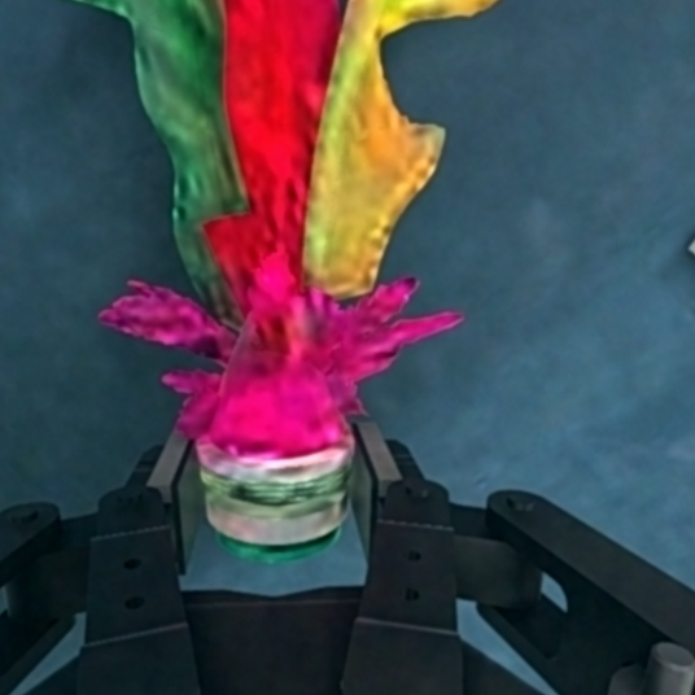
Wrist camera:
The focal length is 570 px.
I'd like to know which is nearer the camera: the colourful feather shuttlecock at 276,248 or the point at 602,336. Looks like the colourful feather shuttlecock at 276,248.
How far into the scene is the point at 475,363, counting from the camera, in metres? It's roughly 0.224 meters from the lens.
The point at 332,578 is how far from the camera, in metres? Estimated at 0.241 meters.
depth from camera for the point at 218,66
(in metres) The point at 218,66 sits about 0.138 meters away.
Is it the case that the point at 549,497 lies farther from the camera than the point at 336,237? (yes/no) yes
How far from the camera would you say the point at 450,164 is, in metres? Approximately 0.205 meters.
